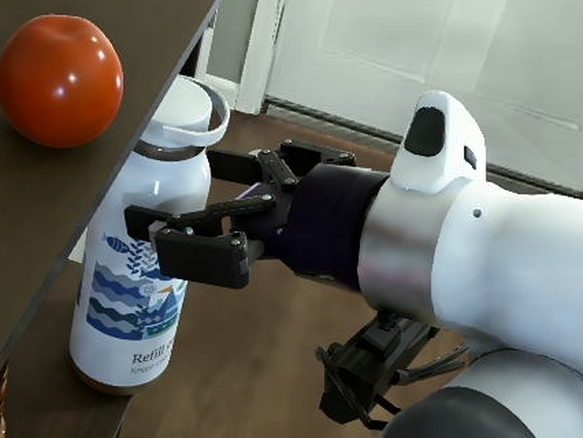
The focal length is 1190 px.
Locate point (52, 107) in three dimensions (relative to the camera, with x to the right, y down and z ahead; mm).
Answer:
(-104, -48, 514)

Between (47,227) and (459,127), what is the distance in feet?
0.92

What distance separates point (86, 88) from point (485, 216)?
0.24m

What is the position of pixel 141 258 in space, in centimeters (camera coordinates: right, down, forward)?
(-10.1, 2.6, 80.3)

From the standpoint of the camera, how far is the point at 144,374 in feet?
2.90

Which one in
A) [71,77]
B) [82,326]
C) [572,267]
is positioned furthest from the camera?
[82,326]

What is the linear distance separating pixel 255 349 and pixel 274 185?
179.3 cm

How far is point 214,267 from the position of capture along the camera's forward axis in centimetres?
69.9

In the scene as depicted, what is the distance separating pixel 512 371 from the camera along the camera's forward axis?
0.64 m

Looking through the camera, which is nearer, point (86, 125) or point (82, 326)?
point (86, 125)

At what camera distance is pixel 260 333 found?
2570mm

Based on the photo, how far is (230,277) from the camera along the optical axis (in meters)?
0.70

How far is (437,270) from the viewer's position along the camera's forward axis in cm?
64.7

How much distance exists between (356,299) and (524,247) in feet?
6.90

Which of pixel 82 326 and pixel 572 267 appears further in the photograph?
pixel 82 326

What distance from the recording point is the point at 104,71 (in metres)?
0.52

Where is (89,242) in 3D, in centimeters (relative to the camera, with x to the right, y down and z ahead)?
(-14.0, 1.7, 82.4)

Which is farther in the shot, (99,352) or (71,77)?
(99,352)

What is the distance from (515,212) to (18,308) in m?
0.29

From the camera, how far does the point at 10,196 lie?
1.684ft

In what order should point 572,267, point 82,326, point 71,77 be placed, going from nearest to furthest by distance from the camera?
point 71,77
point 572,267
point 82,326

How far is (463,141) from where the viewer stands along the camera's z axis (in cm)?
69.5

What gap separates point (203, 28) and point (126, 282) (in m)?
0.22
